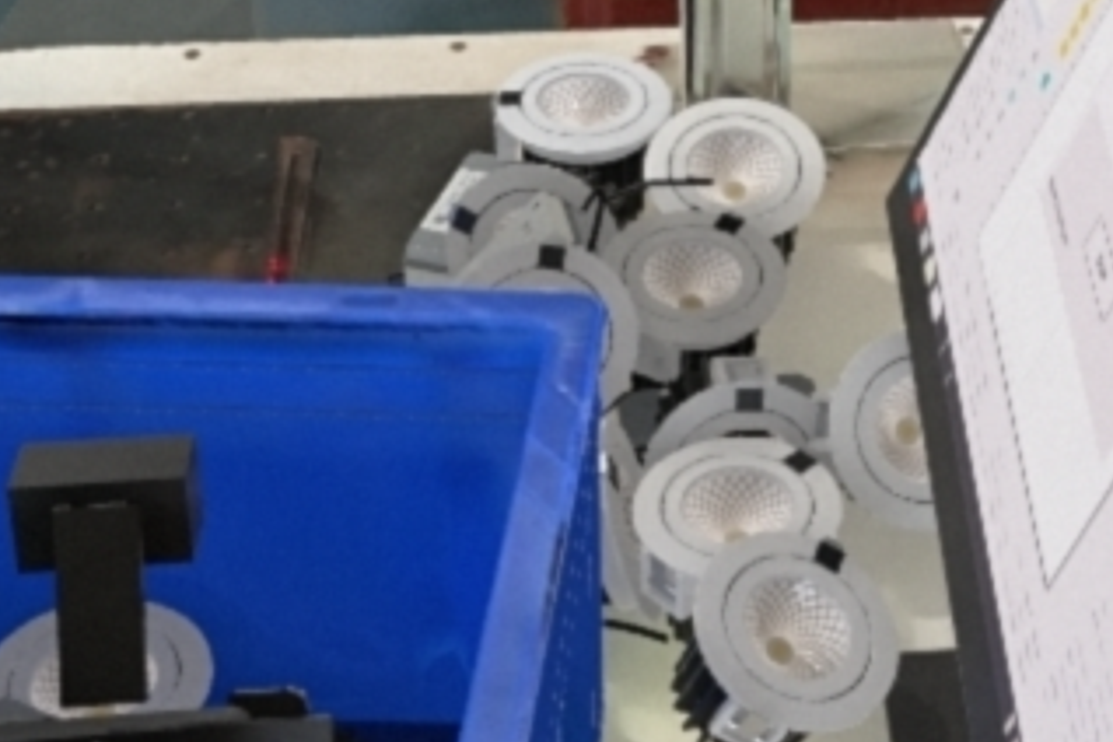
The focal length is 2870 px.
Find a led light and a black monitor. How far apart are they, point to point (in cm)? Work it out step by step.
Led light: at (743, 673), depth ≈ 111.6 cm
Black monitor: at (1069, 218), depth ≈ 111.9 cm
Difference across the image ≈ 21.7 cm
Depth difference = 111.9 - 111.6 = 0.3 cm
Straight-line distance = √(difference across the image² + depth difference²) = √(21.7² + 0.3²) = 21.7 cm
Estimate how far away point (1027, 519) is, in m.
1.070
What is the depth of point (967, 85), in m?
1.269
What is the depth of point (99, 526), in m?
0.695
